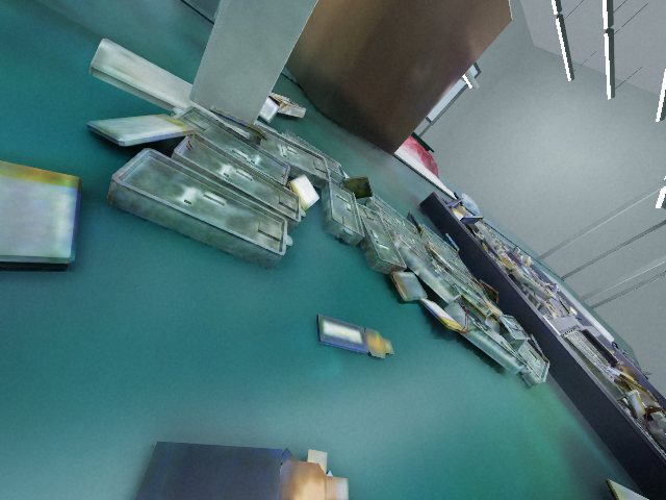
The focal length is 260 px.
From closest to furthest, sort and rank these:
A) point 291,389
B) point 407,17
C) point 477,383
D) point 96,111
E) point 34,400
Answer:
point 34,400 < point 291,389 < point 96,111 < point 477,383 < point 407,17

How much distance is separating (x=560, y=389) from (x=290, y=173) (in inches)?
12.58

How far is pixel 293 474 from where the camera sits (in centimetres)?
6.1

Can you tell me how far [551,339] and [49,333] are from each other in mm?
360

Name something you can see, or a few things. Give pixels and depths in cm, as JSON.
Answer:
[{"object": "clear case", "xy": [223, 160], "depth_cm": 12.3}]

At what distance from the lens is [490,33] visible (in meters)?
0.433

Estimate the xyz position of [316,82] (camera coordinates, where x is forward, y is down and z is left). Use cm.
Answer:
(40.1, -26.1, 2.5)

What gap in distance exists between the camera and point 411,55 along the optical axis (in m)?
0.395

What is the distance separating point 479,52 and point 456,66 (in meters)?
0.047

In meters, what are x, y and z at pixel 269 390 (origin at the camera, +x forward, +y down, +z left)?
(0.076, 0.041, 0.019)

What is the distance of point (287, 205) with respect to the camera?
132mm

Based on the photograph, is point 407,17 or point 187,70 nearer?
point 187,70

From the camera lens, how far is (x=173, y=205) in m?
0.085

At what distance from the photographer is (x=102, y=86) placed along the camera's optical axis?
0.117 metres

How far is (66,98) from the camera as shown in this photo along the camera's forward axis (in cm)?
9.9

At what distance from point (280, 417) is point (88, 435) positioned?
4.1cm

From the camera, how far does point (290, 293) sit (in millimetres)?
107

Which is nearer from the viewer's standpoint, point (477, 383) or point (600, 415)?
point (477, 383)
